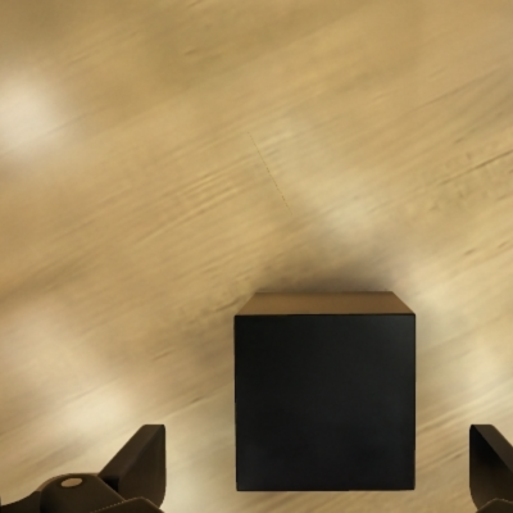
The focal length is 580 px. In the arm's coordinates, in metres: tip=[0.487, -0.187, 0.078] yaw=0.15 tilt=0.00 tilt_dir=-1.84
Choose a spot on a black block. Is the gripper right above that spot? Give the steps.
Black block: at (345, 387)
Going straight down, the gripper lands at: (317, 407)
Offset right in the image ~ 0.010 m
Offset up in the image ~ 0.007 m
Image right, in the arm's axes = (cos(yaw), sin(yaw)) = (cos(0.15), sin(0.15)) = (0.989, 0.149)
Image up, in the arm's axes = (-sin(yaw), cos(yaw)) = (-0.149, 0.989)
Move = offset right * image right + offset up * image up = 0.010 * (0.989, 0.149) + 0.007 * (-0.149, 0.989) = (0.009, 0.008) m
Goal = tip + move = (0.487, -0.187) + (0.009, 0.008) = (0.496, -0.179) m
Distance to move = sqrt(0.009**2 + 0.008**2) = 0.012 m
Lined up (within 0.02 m)? 0.012 < 0.02, so yes
